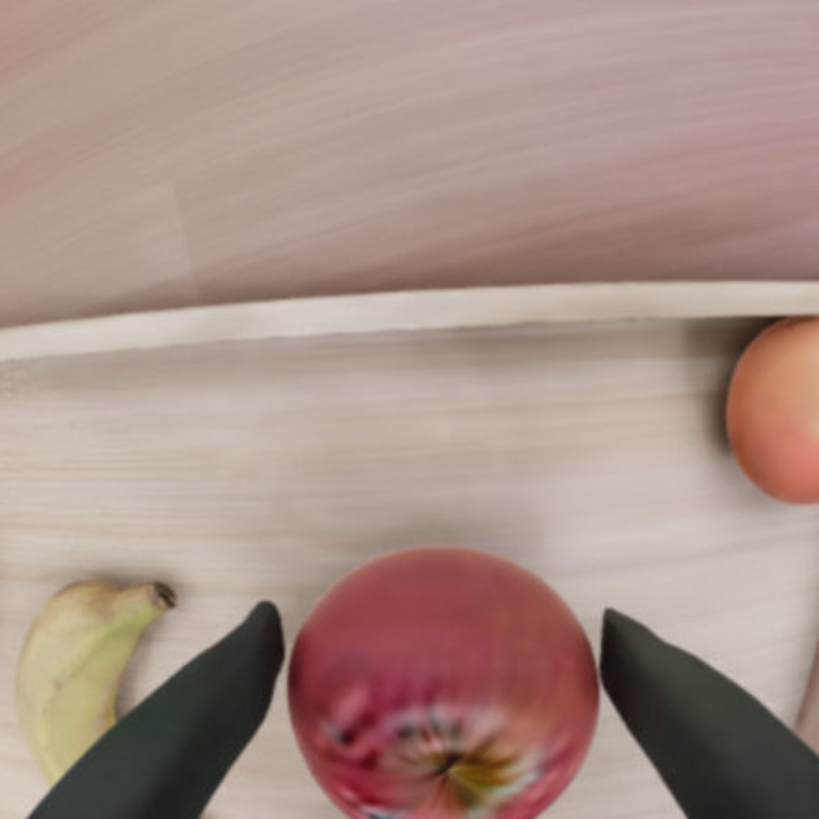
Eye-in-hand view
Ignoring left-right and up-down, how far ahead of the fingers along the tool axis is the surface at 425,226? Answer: Roughly 0.031m.
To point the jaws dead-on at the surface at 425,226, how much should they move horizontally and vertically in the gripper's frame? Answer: 0.004m left and 0.100m up.
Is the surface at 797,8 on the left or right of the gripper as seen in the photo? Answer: Right.
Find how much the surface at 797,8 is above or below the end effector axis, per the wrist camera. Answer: 0.183m up.
